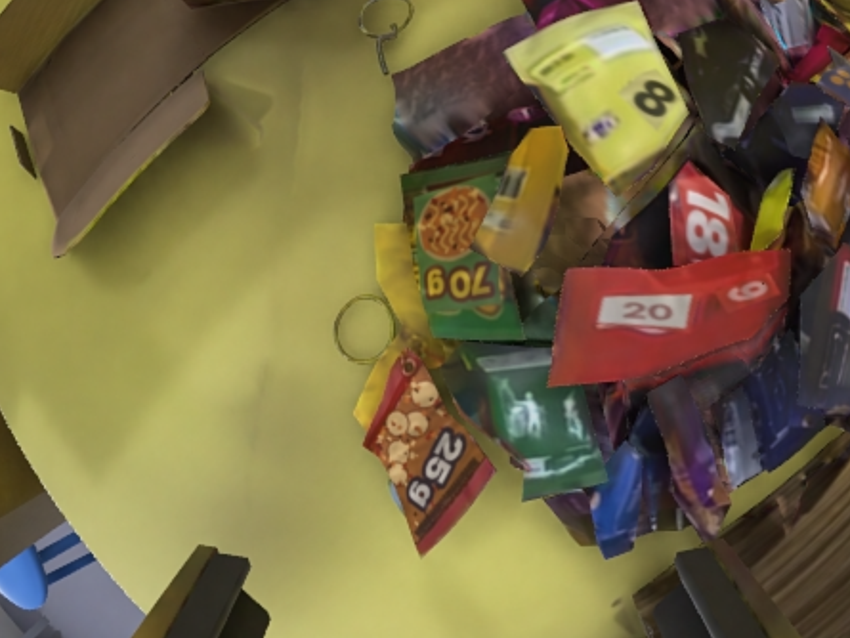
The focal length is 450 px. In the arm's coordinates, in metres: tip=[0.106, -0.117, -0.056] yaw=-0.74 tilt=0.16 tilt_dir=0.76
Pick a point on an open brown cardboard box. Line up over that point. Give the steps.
Open brown cardboard box: pixel (77, 46)
Where the gripper would land: (457, 475)
Gap right in the image ≈ -0.204 m
Gap up in the image ≈ 0.201 m
Image right, in the arm's axes = (cos(yaw), sin(yaw)) = (cos(-0.74), sin(-0.74)) = (0.738, -0.674)
Image up, in the arm's axes = (-sin(yaw), cos(yaw)) = (0.674, 0.738)
Move = gap right × image right + gap up × image up = -0.204 × (0.738, -0.674) + 0.201 × (0.674, 0.738) = (-0.015, 0.286) m
Target = tip + move = (0.106, -0.117) + (-0.015, 0.286) = (0.091, 0.169) m
Distance to move = √((-0.015)² + 0.286²) = 0.286 m
Already lined up (within 0.02 m)? 0.286 ≥ 0.02, so no
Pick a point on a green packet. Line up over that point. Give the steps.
Green packet: pixel (545, 449)
Where the gripper would land: (457, 475)
Gap right in the image ≈ 0.028 m
Gap up in the image ≈ 0.007 m
Image right, in the arm's axes = (cos(yaw), sin(yaw)) = (cos(-0.74), sin(-0.74)) = (0.738, -0.674)
Image up, in the arm's axes = (-sin(yaw), cos(yaw)) = (0.674, 0.738)
Move = gap right × image right + gap up × image up = 0.028 × (0.738, -0.674) + 0.007 × (0.674, 0.738) = (0.025, -0.014) m
Target = tip + move = (0.106, -0.117) + (0.025, -0.014) = (0.131, -0.131) m
Distance to move = √(0.025² + (-0.014)²) = 0.029 m
Already lined up (within 0.02 m)? 0.029 ≥ 0.02, so no
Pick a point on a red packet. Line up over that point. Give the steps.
Red packet: pixel (722, 295)
Where the gripper would land: (457, 475)
Gap right in the image ≈ 0.071 m
Gap up in the image ≈ 0.058 m
Image right, in the arm's axes = (cos(yaw), sin(yaw)) = (cos(-0.74), sin(-0.74)) = (0.738, -0.674)
Image up, in the arm's axes = (-sin(yaw), cos(yaw)) = (0.674, 0.738)
Move = gap right × image right + gap up × image up = 0.071 × (0.738, -0.674) + 0.058 × (0.674, 0.738) = (0.091, -0.005) m
Target = tip + move = (0.106, -0.117) + (0.091, -0.005) = (0.197, -0.122) m
Distance to move = √(0.091² + (-0.005)²) = 0.091 m
Already lined up (within 0.02 m)? 0.091 ≥ 0.02, so no
